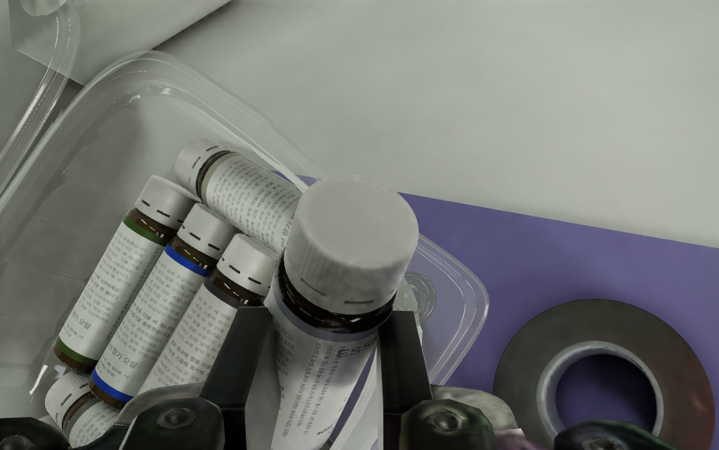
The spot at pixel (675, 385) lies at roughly fifteen centimetres from the camera.
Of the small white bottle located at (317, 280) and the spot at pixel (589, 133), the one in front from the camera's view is the small white bottle located at (317, 280).
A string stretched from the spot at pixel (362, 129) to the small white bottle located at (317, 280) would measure fourteen centimetres.
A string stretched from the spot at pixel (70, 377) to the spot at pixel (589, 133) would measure twenty centimetres.
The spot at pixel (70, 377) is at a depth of twenty-four centimetres.
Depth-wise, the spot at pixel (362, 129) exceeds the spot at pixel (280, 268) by twelve centimetres.
